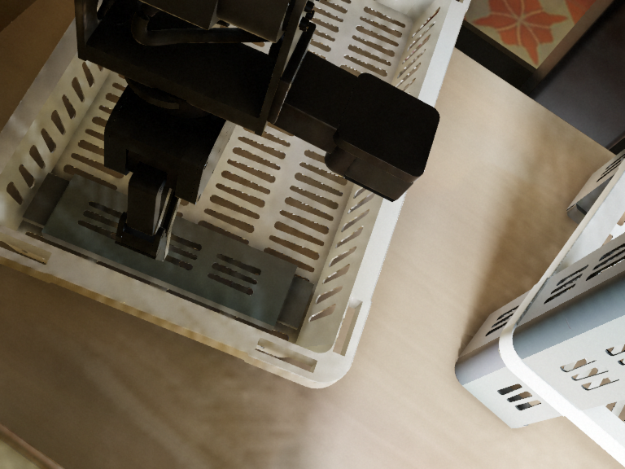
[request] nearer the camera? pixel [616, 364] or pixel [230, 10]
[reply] Pixel [230, 10].
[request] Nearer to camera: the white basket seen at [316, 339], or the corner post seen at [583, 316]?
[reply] The corner post.
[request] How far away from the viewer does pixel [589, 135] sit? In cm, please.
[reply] 106.9 centimetres.
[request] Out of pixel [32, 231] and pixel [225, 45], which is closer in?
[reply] Pixel [225, 45].
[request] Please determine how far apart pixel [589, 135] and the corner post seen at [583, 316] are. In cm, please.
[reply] 75.1 centimetres.
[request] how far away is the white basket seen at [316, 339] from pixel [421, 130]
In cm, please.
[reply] 20.8 centimetres.
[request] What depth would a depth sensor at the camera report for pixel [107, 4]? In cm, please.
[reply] 32.1 centimetres.
